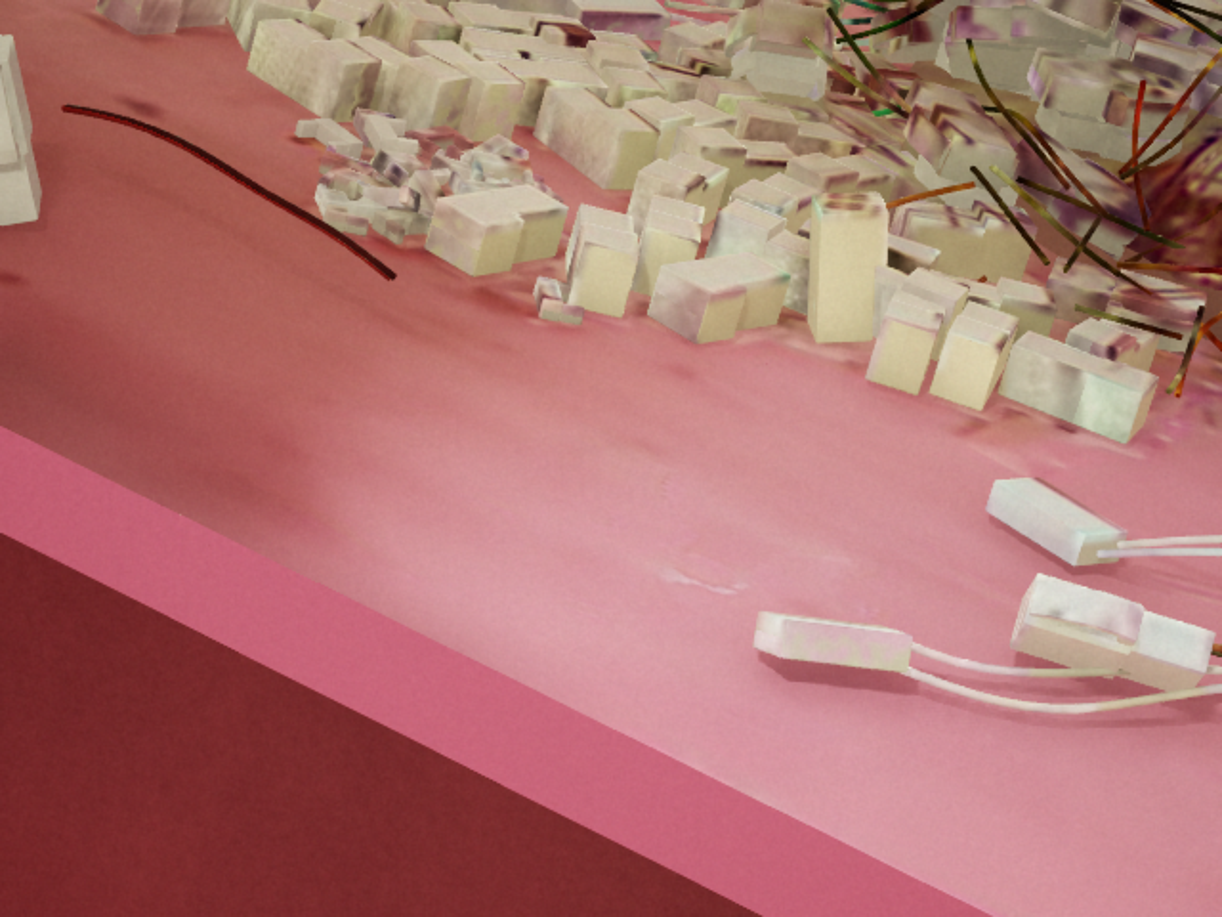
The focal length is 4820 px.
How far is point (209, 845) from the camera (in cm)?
130.2
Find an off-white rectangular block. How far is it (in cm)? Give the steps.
Position in the image: (1093, 398)
Opposite edges: (1008, 360), (1147, 412)
Apparent size = √((1147 - 1008)² + (412 - 360)²) = 148 px
True size ≈ 2.6 cm
Depth = focal length × true size / apparent size = 4820 × 2.6 / 148 = 84.7 cm
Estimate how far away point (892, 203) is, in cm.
88.2
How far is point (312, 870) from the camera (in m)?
1.288
